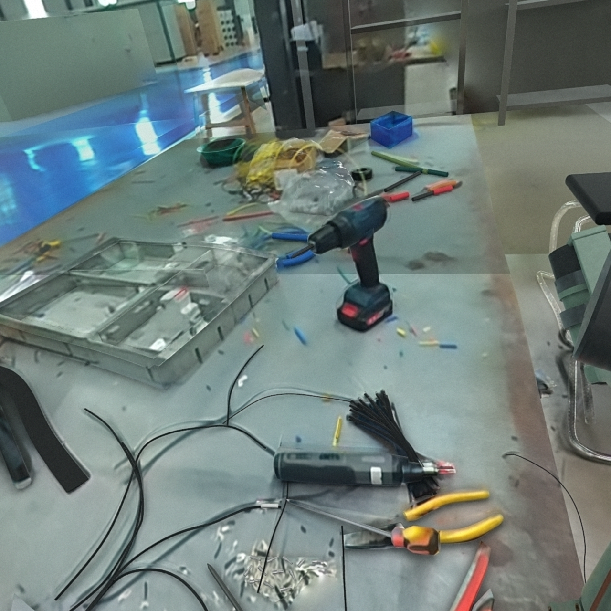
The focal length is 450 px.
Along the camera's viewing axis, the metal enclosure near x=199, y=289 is 0.97 m out.
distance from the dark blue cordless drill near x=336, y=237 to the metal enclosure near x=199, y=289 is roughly 0.39 m
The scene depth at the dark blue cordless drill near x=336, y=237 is 0.71 m.
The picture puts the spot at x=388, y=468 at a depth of 0.53 m.
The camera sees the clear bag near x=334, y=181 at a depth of 1.33 m.
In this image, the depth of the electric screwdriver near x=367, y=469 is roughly 0.53 m.
